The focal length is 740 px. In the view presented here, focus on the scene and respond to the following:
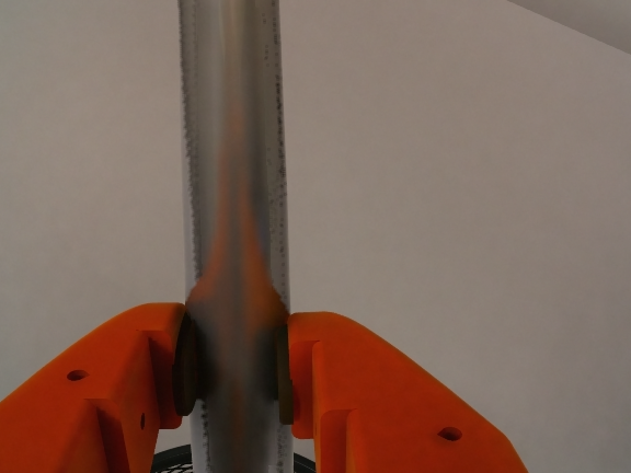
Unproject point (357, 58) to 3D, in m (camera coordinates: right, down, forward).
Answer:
(0.026, -0.111, 0.458)

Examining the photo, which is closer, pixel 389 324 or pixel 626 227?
pixel 389 324

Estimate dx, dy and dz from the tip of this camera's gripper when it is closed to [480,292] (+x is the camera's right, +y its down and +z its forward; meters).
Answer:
(0.078, 0.018, 0.274)

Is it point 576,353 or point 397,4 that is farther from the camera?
point 397,4

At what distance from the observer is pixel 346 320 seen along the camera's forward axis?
0.224 feet

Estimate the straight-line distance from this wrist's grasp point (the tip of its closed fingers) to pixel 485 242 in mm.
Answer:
306

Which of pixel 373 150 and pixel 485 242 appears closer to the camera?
pixel 485 242

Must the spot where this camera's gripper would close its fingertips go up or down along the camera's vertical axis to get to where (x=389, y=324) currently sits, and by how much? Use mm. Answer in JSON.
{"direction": "down", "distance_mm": 32}

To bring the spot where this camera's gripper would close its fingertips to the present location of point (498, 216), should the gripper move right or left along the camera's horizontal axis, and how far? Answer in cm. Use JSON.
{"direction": "right", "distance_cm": 9.4}

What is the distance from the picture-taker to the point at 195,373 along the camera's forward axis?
2.84 inches

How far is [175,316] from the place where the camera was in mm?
68

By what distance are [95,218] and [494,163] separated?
0.213 meters

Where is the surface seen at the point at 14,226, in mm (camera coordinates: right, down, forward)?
(-145, -5, 358)

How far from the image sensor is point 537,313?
0.344m

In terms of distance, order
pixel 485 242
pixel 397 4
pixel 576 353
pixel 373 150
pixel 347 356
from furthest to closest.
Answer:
pixel 397 4, pixel 373 150, pixel 485 242, pixel 576 353, pixel 347 356

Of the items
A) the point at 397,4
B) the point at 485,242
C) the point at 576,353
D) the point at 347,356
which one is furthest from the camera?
the point at 397,4

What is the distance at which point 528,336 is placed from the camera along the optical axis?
0.336 meters

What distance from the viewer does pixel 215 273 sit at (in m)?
0.066

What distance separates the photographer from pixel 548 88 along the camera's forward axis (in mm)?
451

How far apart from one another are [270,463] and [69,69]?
0.404m

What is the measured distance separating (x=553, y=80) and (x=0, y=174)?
12.80 inches

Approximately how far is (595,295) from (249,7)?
1.079ft

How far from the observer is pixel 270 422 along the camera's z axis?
73mm

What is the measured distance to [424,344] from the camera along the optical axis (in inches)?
12.98

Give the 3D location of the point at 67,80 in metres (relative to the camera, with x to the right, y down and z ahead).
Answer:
(-0.143, -0.090, 0.428)

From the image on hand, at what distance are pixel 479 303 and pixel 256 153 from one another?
29.7cm

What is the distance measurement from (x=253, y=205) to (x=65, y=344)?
0.278 metres
